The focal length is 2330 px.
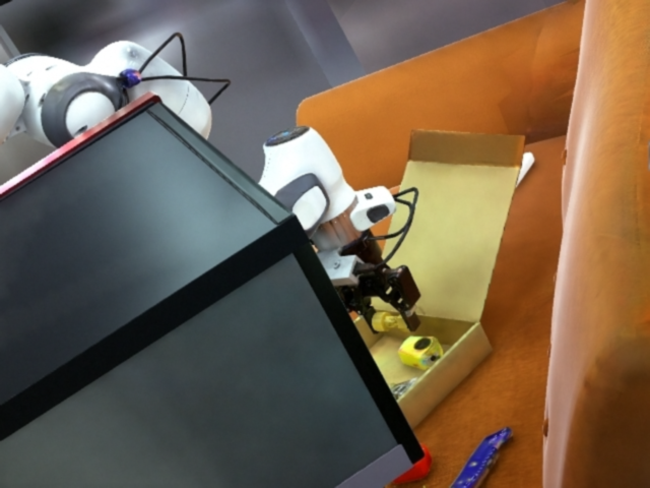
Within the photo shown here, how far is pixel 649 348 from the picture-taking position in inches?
95.43

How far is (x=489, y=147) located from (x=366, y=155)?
2.059ft

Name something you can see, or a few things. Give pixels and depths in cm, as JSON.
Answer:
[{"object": "blue utility knife", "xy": [480, 463], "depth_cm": 315.4}, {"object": "yellow tape measure", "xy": [432, 353], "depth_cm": 345.0}]

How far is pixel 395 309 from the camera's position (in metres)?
3.545

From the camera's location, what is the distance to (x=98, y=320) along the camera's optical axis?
187.3 centimetres

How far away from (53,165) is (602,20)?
1.272 meters

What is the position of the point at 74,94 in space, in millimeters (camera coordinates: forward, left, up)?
(2926, 314, 188)

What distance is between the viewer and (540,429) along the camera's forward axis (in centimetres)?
321.1

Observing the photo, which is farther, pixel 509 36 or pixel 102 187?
pixel 509 36

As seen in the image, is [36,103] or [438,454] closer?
[36,103]

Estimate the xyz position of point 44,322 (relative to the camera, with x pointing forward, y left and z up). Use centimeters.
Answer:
(191.4, 23.1, -6.5)

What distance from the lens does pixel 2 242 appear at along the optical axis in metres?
2.088

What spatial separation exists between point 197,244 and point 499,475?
1325mm

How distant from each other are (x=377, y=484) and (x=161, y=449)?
199 mm

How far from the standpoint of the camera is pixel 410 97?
13.324ft

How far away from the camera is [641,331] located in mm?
2433

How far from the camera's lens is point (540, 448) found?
3.170 m

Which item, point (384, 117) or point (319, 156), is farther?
point (384, 117)
